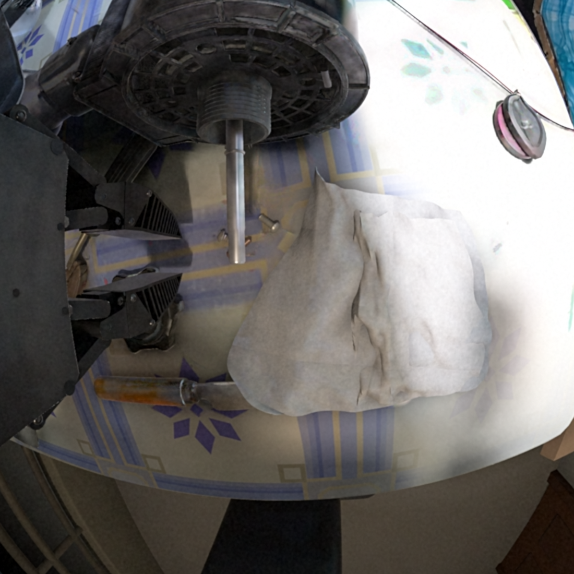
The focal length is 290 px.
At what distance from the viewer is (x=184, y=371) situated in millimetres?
219

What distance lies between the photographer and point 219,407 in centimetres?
20.8

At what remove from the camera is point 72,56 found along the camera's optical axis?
0.114 meters

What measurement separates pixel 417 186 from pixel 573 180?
171mm

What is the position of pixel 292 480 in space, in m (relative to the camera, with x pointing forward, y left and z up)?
(0.224, -0.007, -0.172)

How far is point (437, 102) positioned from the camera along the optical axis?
0.170 metres

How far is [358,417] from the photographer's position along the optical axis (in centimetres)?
20.9

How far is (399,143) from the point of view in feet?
0.587

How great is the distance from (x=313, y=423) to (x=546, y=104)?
34.7 cm

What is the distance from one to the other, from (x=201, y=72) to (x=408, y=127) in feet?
0.480

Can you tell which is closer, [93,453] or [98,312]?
[98,312]

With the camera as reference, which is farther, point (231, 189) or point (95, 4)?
point (95, 4)

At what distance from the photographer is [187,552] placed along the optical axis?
1.171 meters

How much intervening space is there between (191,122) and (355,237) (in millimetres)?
126

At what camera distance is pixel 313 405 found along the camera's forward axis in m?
0.192

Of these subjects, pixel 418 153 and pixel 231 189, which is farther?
pixel 418 153

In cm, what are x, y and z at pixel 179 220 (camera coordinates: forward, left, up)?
(20.2, 7.8, 4.9)
